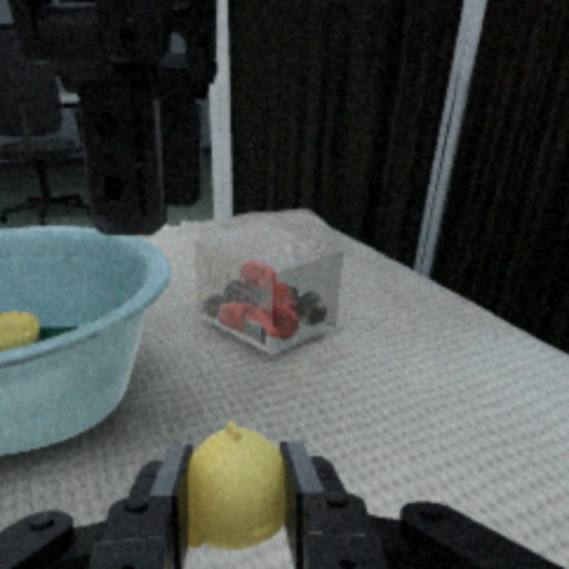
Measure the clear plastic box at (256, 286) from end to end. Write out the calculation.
Real span: about 13.0 cm
Edges: (197, 280), (338, 296)
Span in pixels = sqrt((338 - 197)^2 + (296 - 280)^2) = 142 px
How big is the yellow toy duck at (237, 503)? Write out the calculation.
Real span: about 3.3 cm
Edges: (237, 426), (237, 549)
Span in pixels = 549 - 426 = 123 px
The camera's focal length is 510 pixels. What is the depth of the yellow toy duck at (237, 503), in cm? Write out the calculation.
Depth = focal length * real span / span in pixels = 510 * 3.3 / 123 = 13.7 cm
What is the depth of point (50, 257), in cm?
46.4
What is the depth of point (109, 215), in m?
0.147
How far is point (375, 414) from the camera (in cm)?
36.2
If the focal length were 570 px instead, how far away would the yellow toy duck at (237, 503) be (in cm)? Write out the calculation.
Depth = focal length * real span / span in pixels = 570 * 3.3 / 123 = 15.3 cm
